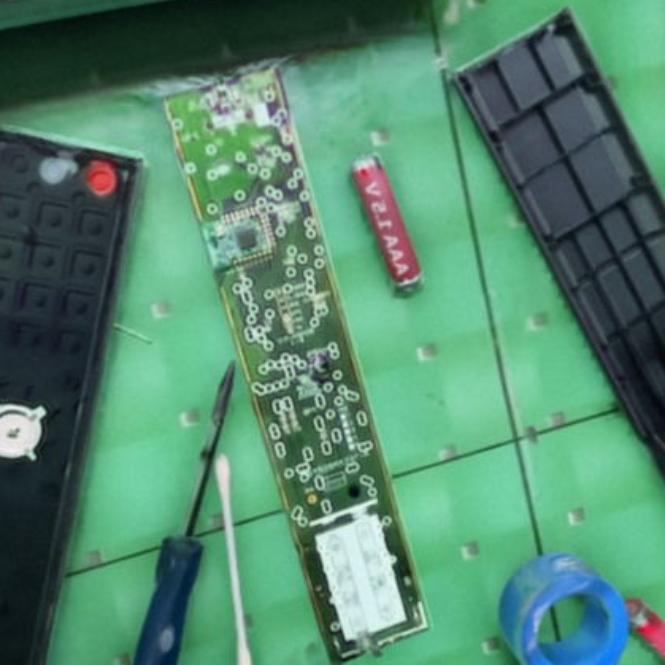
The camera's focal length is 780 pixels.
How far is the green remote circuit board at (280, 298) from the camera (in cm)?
25.4
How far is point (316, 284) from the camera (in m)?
0.246
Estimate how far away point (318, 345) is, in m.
0.248
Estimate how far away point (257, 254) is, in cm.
24.0
